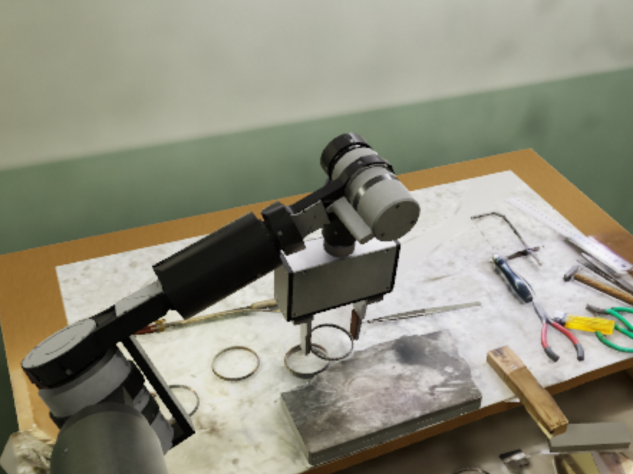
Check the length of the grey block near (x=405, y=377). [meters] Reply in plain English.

My estimate is 0.26 meters.

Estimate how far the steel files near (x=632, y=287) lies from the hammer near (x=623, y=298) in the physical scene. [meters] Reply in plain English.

Straight line: 0.04 meters.

